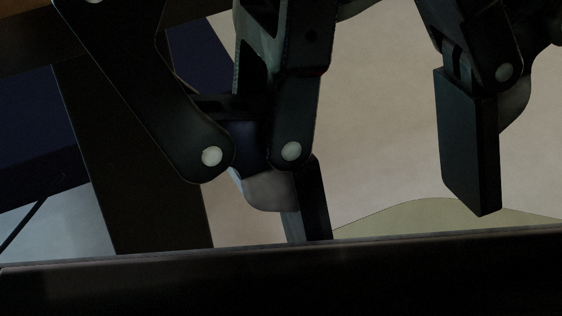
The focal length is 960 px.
Question: Need depth of point column 117, row 23 from the camera. Give it in meters. Reply in plain English.
Answer: Seen from the camera, point column 117, row 23 lies at a depth of 0.191m.

Question: Does point column 445, row 72 or point column 194, row 180 sit farther from the camera? Reply in plain English.
Answer: Of the pair point column 445, row 72 and point column 194, row 180, the one farther out is point column 445, row 72.

Question: Point column 131, row 262 is how far from point column 215, row 283? Give it in meters. Reply in plain English.
Answer: The distance from point column 215, row 283 to point column 131, row 262 is 0.023m.

Question: Estimate how far from the lens point column 317, row 263 is. Give it in meters. Reply in plain English.
Answer: Seen from the camera, point column 317, row 263 lies at a depth of 0.228m.

Question: How far is point column 117, row 23 located from point column 317, row 263? Give it in meters. Reply in plain English.
Answer: Measured point to point, point column 117, row 23 and point column 317, row 263 are 0.076m apart.

